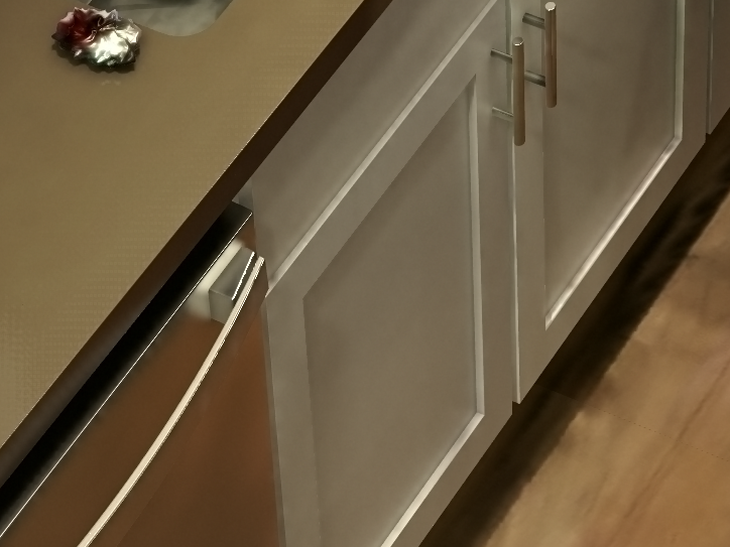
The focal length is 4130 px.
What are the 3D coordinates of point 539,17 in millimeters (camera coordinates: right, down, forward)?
(159, -232, 3745)

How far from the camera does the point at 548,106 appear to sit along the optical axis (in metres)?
3.811

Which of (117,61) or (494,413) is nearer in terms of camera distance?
(117,61)

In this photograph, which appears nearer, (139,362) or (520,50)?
(139,362)

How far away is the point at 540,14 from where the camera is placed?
3811 mm

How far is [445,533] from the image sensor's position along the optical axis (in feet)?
13.792

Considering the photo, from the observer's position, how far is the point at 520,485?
424.3cm

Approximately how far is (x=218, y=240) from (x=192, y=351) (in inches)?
3.63

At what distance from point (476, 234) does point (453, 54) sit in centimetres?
27.0

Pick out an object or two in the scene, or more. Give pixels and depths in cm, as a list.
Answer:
- crumpled shiny ball (99, 34): 334.4 cm

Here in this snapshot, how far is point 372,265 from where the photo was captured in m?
3.655

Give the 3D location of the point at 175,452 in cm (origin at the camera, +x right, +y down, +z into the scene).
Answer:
(-14.9, 14.1, 325.1)

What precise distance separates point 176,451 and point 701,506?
108.4cm

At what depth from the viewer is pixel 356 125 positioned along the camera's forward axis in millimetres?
3505

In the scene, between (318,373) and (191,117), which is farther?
(318,373)

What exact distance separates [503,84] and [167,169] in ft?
1.889

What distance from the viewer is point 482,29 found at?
366.7cm

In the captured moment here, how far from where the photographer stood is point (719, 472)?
4242 millimetres
